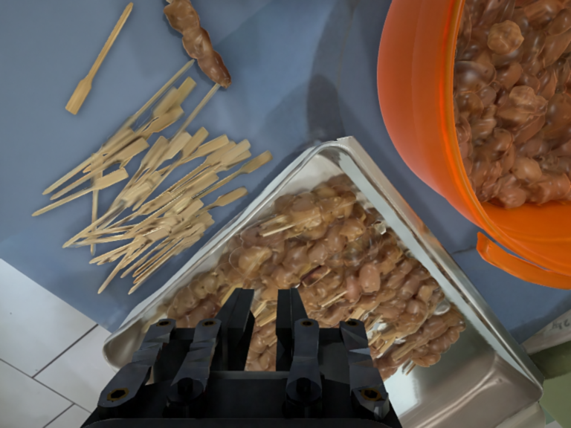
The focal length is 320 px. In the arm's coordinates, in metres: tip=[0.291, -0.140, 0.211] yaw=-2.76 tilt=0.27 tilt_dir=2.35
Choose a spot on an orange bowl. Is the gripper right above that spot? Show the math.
Orange bowl: pixel (541, 241)
Going straight down, the gripper lands at: (259, 231)
Error right in the image ≈ 0.227 m
Error up in the image ≈ 0.015 m, ignoring height (the point only appears below the landing spot because of the viewpoint)
Image right, in the arm's axes = (cos(yaw), sin(yaw)) = (cos(-2.76), sin(-2.76)) = (-0.928, -0.372)
Image up, in the arm's axes = (-sin(yaw), cos(yaw)) = (0.372, -0.928)
Move = error right × image right + error up × image up = 0.227 × (-0.928, -0.372) + 0.015 × (0.372, -0.928) = (-0.205, -0.098) m
New position = tip + move = (0.291, -0.140) + (-0.205, -0.098) = (0.086, -0.238) m
Length of the move = √((-0.205)² + (-0.098)²) = 0.227 m
Lined up (within 0.02 m)? 0.227 ≥ 0.02, so no
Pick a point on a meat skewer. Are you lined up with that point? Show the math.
Meat skewer: pixel (200, 43)
Going straight down, the gripper lands at: (259, 231)
Error right in the image ≈ -0.044 m
Error up in the image ≈ 0.164 m
Image right, in the arm's axes = (cos(yaw), sin(yaw)) = (cos(-2.76), sin(-2.76)) = (-0.928, -0.372)
Image up, in the arm's axes = (-sin(yaw), cos(yaw)) = (0.372, -0.928)
Move = error right × image right + error up × image up = -0.044 × (-0.928, -0.372) + 0.164 × (0.372, -0.928) = (0.102, -0.136) m
New position = tip + move = (0.291, -0.140) + (0.102, -0.136) = (0.393, -0.276) m
Length of the move = √(0.102² + (-0.136)²) = 0.170 m
Lined up (within 0.02 m)? 0.170 ≥ 0.02, so no
